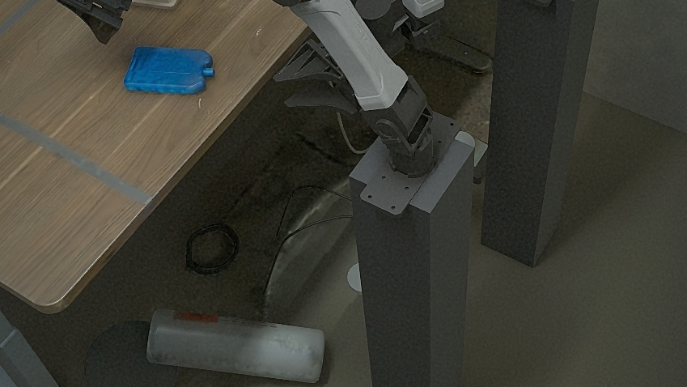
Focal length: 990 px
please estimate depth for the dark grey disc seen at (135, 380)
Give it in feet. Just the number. 7.2
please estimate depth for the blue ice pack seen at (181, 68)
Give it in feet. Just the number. 5.3
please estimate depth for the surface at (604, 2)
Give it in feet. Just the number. 7.9
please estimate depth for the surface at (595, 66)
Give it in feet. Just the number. 8.5
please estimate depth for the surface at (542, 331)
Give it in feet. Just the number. 7.5
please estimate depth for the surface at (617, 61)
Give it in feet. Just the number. 8.3
